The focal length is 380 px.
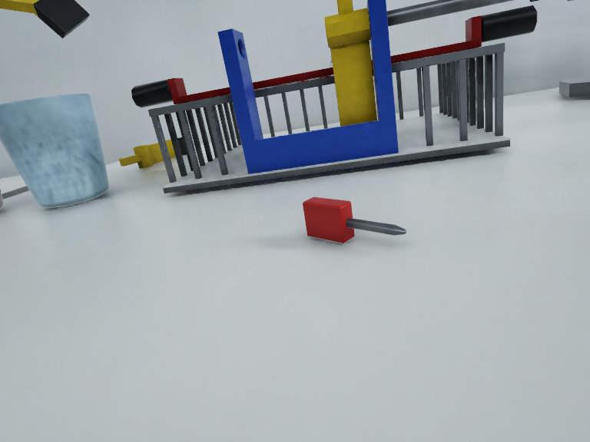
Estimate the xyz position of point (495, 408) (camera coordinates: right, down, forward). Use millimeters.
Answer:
(35, 32, 65)

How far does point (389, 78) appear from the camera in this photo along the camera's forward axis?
0.23 metres

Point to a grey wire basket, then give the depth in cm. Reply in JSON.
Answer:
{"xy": [243, 161], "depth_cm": 32.1}

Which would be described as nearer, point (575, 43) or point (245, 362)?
point (245, 362)

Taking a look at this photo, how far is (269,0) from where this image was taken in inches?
21.56

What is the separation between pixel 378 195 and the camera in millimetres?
193

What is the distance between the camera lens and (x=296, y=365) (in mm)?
84

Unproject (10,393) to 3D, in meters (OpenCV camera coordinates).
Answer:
(-0.069, 0.042, 0.092)

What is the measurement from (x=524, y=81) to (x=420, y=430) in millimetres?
596

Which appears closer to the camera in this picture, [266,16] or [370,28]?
[370,28]

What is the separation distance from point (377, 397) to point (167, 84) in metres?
0.29

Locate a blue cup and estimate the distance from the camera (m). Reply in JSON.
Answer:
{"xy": [44, 155], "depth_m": 0.288}

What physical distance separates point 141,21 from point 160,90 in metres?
0.39

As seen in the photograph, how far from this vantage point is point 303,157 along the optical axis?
0.830 feet

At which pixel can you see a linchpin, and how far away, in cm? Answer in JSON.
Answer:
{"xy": [319, 220], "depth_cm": 14.4}

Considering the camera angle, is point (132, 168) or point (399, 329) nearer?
point (399, 329)

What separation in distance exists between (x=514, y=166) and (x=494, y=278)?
124 mm

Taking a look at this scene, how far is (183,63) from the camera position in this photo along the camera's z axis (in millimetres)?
602

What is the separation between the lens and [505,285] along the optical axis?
9.9cm

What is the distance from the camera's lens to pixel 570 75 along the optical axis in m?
0.51
